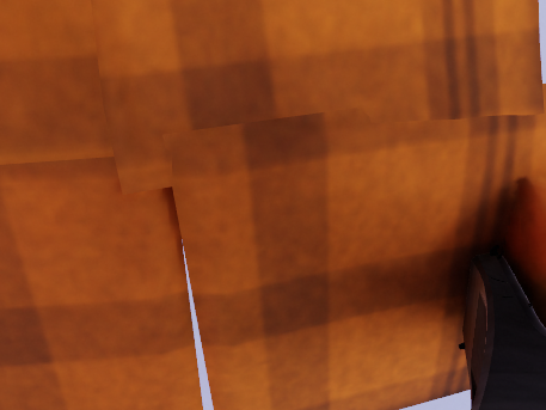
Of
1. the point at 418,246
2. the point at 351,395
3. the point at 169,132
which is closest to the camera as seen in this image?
the point at 169,132

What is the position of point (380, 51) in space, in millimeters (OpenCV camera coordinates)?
(18, -25, 92)

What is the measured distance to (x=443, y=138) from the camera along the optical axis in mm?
98

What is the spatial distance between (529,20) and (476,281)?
5.0 centimetres

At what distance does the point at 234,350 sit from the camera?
11.6 cm

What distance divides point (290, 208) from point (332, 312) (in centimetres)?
2.9

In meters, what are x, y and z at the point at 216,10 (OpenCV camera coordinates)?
(-0.008, -0.029, 0.086)

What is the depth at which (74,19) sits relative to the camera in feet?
0.276

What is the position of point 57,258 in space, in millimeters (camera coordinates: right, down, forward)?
(-36, 9, 101)

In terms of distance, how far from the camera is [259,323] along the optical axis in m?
0.113

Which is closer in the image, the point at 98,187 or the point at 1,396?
the point at 98,187

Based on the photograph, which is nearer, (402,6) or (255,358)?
(402,6)

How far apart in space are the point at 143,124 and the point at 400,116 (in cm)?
4.2

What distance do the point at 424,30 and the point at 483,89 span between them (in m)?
0.015

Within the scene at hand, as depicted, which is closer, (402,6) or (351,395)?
(402,6)

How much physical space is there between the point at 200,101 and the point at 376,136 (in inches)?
1.19

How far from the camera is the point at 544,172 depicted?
10.5cm

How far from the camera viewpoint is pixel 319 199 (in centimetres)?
10.0

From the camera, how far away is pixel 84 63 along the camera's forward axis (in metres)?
0.086

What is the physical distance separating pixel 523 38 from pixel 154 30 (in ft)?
0.206

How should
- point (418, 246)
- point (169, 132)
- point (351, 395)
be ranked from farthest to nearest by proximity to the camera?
point (351, 395), point (418, 246), point (169, 132)

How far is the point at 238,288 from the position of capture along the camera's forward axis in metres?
0.107

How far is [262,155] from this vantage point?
9.3 centimetres
